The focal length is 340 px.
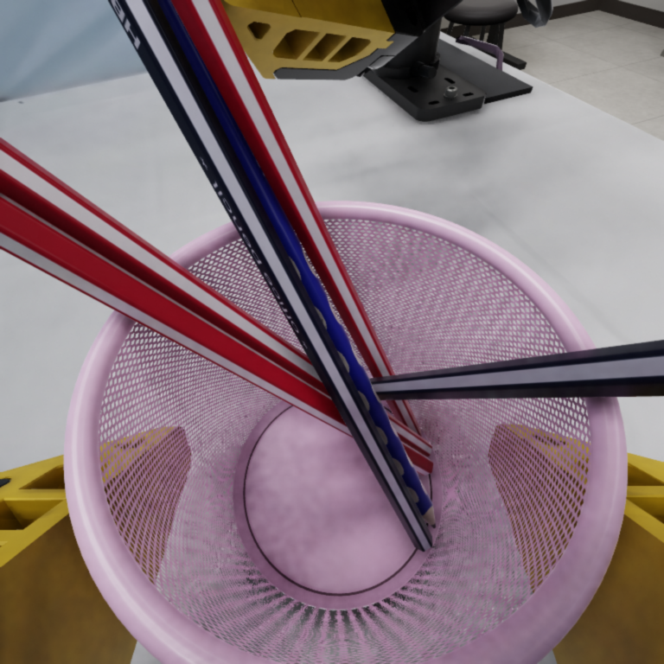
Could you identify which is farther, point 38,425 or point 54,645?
point 38,425

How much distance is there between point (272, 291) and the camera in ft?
0.252

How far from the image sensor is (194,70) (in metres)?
0.063

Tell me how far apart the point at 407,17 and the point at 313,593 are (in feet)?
0.618

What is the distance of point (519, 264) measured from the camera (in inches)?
2.75

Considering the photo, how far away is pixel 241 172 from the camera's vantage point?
0.067 meters

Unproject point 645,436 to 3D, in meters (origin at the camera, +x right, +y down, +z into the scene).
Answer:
(0.130, 0.043, 0.141)

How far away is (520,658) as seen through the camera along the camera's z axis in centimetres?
3.5

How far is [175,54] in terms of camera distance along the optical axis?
0.189 ft

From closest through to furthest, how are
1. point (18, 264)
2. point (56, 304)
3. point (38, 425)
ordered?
1. point (38, 425)
2. point (56, 304)
3. point (18, 264)

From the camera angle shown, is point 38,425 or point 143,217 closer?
point 38,425

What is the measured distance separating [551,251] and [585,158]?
118 mm

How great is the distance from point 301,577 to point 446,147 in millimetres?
308

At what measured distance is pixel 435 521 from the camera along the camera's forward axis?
12.0cm

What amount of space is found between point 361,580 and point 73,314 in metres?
0.204

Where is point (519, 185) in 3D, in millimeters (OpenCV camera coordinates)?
(136, -106, 246)

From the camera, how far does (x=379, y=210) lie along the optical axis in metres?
0.082

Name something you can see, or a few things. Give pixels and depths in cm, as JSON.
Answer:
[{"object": "dark striped pencil", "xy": [558, 369], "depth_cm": 5.3}, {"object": "pink mesh pen holder", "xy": [290, 494], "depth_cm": 13.0}, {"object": "red striped pencil", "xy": [105, 281], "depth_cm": 5.6}]
